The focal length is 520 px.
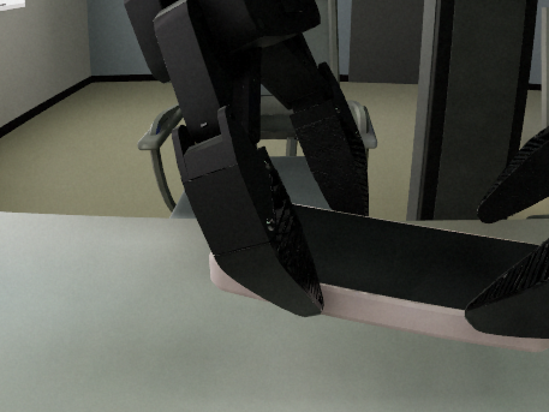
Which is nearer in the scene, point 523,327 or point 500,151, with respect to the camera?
point 523,327

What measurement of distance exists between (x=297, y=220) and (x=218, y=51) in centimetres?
7.5

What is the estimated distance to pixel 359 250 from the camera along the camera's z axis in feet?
0.81

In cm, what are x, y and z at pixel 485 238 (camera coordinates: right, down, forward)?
(11.1, 1.8, 25.5)

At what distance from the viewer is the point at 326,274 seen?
228 mm

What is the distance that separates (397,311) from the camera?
21.0 centimetres

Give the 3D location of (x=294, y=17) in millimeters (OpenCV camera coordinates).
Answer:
(8, -84, 219)

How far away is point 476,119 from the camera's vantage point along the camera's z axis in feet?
2.21

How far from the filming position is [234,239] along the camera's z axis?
19.1 centimetres

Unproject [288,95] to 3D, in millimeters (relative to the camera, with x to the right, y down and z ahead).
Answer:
(7, -59, 272)

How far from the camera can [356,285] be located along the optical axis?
219 millimetres

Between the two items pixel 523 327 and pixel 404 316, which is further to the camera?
pixel 404 316

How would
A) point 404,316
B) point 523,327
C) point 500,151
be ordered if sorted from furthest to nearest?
point 500,151 → point 404,316 → point 523,327

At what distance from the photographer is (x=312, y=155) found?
0.933 ft

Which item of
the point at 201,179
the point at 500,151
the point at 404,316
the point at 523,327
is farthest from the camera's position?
the point at 500,151

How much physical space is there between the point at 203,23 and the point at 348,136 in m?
0.12

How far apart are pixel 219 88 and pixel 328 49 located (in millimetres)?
1439

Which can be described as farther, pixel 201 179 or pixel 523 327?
pixel 201 179

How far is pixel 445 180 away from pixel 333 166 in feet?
1.59

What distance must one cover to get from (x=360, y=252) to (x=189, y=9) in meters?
0.14

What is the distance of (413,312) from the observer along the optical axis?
207 millimetres

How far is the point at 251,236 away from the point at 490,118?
59.3 cm

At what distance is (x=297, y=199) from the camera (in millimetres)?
1367
